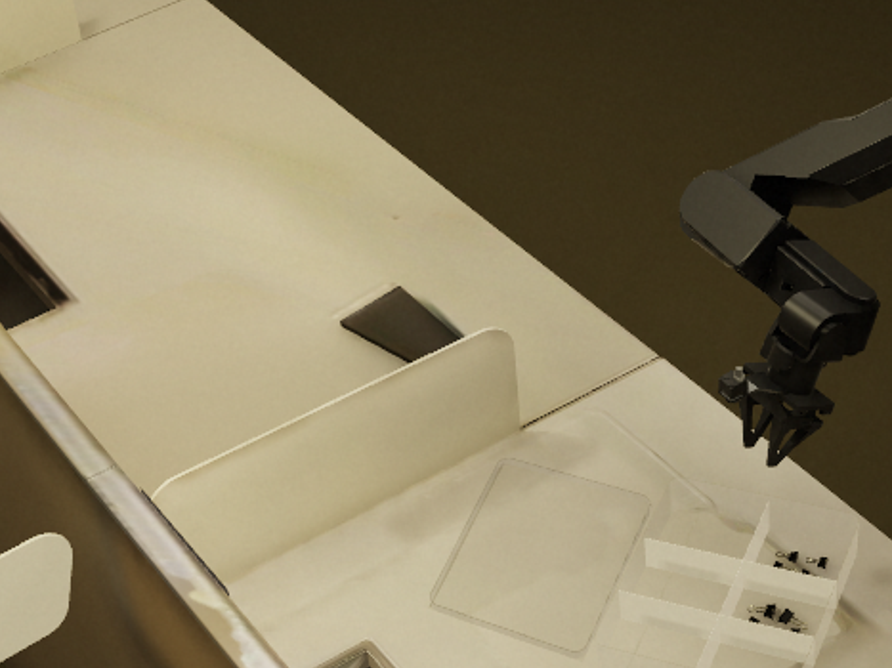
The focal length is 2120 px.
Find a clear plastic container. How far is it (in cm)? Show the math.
Position in the image: (551, 550)
Opposite edges: (464, 526), (830, 620)
Apparent size = √((830 − 464)² + (620 − 526)²) = 378 px
Physical size ≈ 47.2 cm
Distance from the camera = focal length × physical size / apparent size = 2120 × 47.2 / 378 = 264.7 cm
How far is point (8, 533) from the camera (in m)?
3.180
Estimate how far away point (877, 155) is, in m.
2.529
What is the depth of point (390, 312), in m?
3.115
